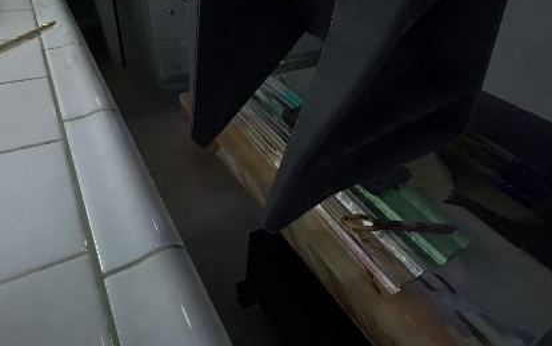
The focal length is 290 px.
proximity winner the spot at [255, 193] vs the spot at [531, 104]: The spot at [255, 193].
proximity winner the spot at [59, 217] vs the spot at [84, 54]: The spot at [59, 217].
proximity winner the spot at [532, 177] vs the spot at [354, 226]: The spot at [354, 226].
estimated depth of the spot at [240, 84]: 15.2 centimetres.
